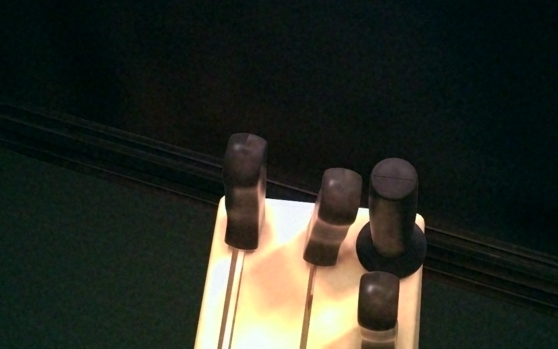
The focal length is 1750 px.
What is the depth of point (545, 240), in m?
0.797
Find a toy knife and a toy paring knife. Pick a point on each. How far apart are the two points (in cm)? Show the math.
Toy knife: at (235, 169), depth ≈ 53.9 cm
Toy paring knife: at (386, 284), depth ≈ 51.9 cm
Difference across the image ≈ 5.7 cm
Depth difference = 53.9 − 51.9 = 2.0 cm
Distance = √(difference across the image² + depth difference²) = √(5.7² + 2.0²) = 6.0 cm
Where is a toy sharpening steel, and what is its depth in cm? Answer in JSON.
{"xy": [395, 217], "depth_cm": 54.3}
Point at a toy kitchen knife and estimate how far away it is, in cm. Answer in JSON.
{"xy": [335, 202], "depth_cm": 53.3}
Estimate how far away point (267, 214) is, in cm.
59.1
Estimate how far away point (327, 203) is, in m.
0.533
